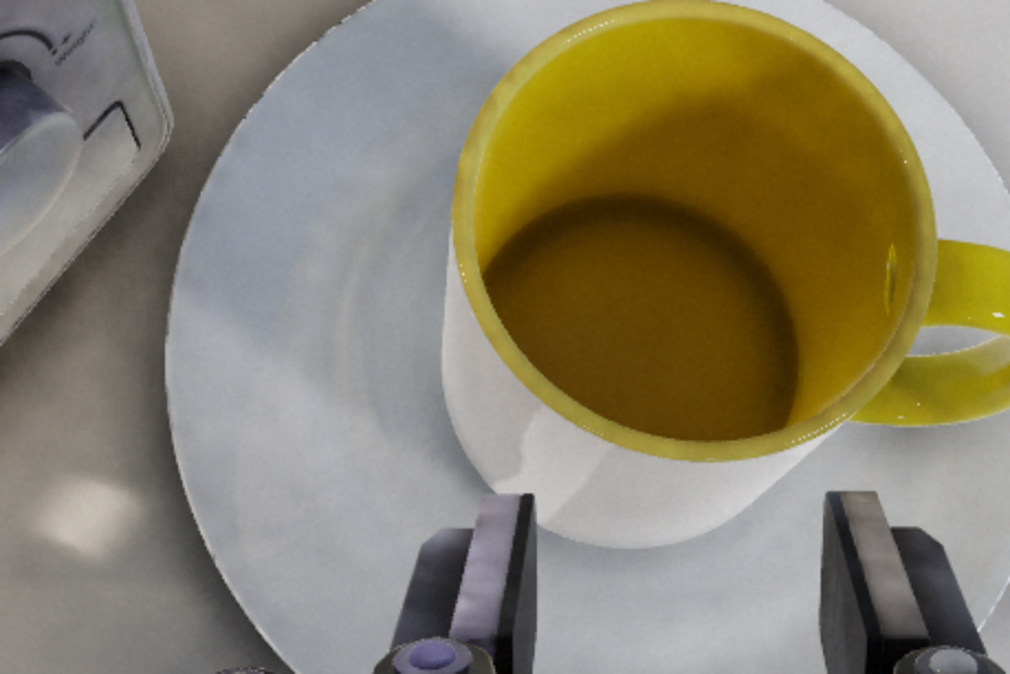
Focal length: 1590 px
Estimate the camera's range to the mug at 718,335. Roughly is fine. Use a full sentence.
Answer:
The distance between the lens and the mug at 718,335 is 0.35 meters.
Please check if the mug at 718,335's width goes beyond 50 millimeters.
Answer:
yes
